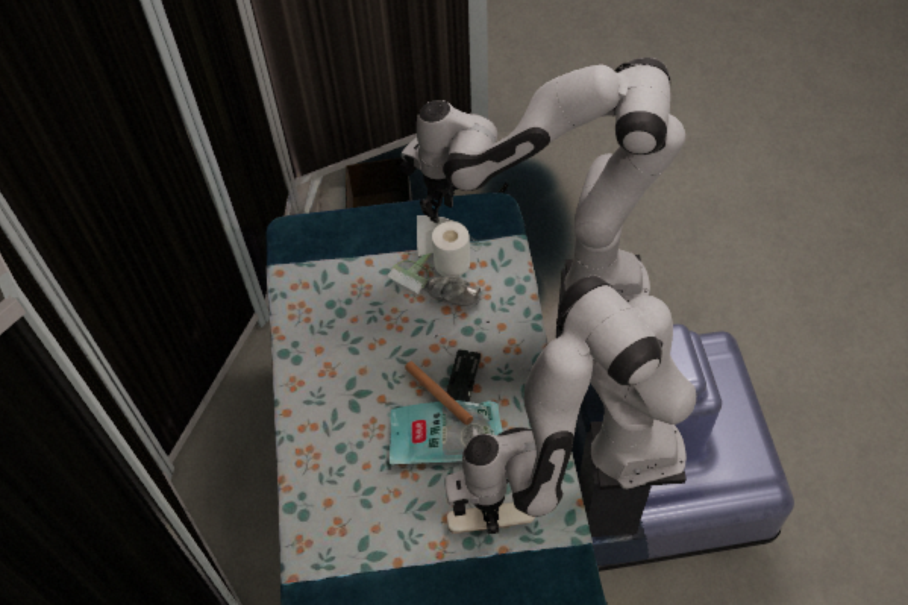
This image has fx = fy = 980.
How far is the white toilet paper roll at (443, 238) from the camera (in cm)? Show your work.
Physical size ≈ 14.3 cm
Endpoints: (443, 216), (443, 271)
Apparent size = 271 - 216 = 55 px
Distance = focal length · physical size / apparent size = 980 · 14.3 / 55 = 254.8 cm
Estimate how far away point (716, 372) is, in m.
2.89
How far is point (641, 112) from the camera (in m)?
1.96
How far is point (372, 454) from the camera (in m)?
2.35
